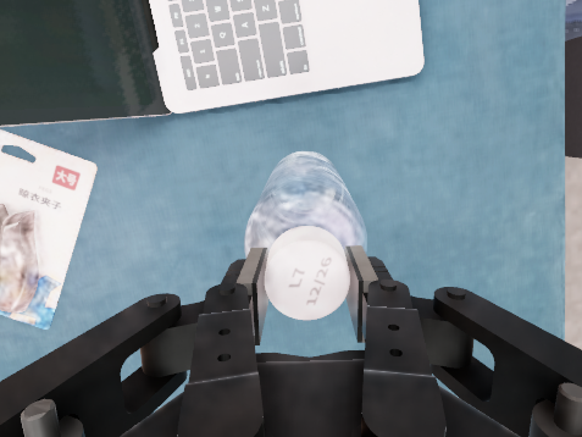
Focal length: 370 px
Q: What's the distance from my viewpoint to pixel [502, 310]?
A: 3.8 inches
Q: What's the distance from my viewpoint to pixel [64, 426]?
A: 3.0 inches
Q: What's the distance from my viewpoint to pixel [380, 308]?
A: 3.5 inches
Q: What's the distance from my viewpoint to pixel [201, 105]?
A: 12.0 inches
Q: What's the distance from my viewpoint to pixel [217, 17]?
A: 11.3 inches
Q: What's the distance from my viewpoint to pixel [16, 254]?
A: 13.3 inches
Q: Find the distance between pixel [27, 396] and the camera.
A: 2.9 inches
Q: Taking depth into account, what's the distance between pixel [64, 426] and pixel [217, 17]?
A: 11.3 inches
